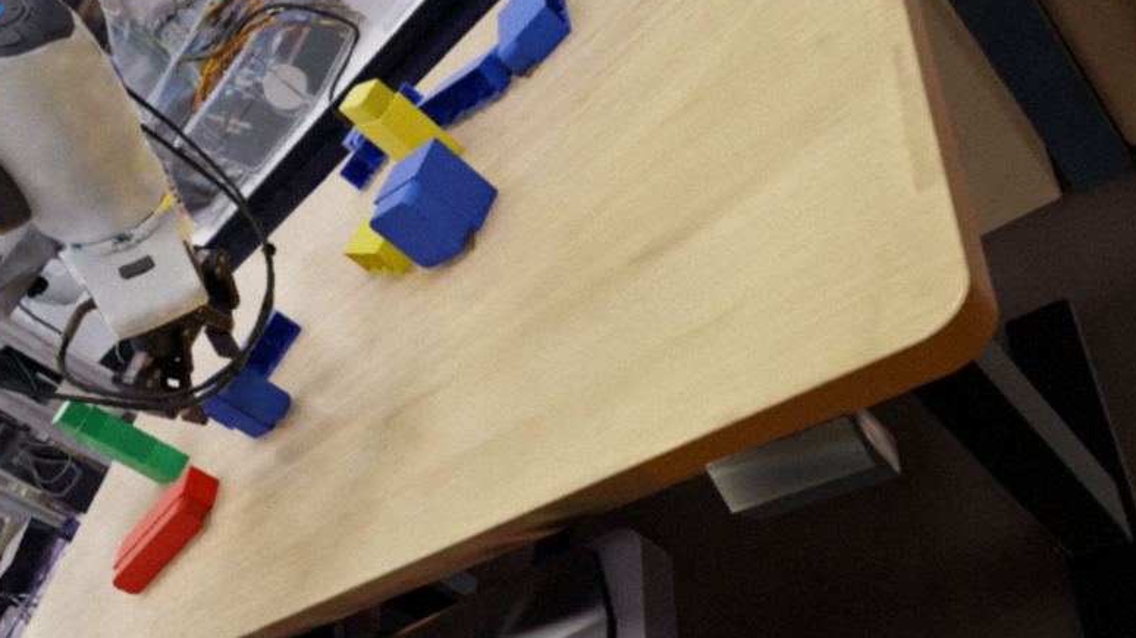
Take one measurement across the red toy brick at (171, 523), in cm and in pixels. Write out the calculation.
True size ≈ 13.8 cm
Edge pixels: (115, 586), (214, 476)
Size in the image = √((214 − 115)² + (586 − 476)²) = 148 px
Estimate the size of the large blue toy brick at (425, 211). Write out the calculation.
True size ≈ 8.4 cm
Edge pixels: (397, 249), (464, 161)
Size in the image = √((464 − 397)² + (249 − 161)²) = 111 px
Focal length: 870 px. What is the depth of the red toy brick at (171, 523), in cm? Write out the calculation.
Distance = focal length × true size ÷ size in the image = 870 × 13.8 ÷ 148 = 81.1 cm
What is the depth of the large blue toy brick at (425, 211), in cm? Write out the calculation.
Distance = focal length × true size ÷ size in the image = 870 × 8.4 ÷ 111 = 65.8 cm
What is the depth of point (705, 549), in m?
1.411
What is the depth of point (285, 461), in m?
0.711
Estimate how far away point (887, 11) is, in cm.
39.5
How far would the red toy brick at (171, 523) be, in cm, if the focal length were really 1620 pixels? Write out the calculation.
Distance = focal length × true size ÷ size in the image = 1620 × 13.8 ÷ 148 = 151.1 cm
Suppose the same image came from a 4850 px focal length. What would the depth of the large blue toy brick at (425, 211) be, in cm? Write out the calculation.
Distance = focal length × true size ÷ size in the image = 4850 × 8.4 ÷ 111 = 367.0 cm
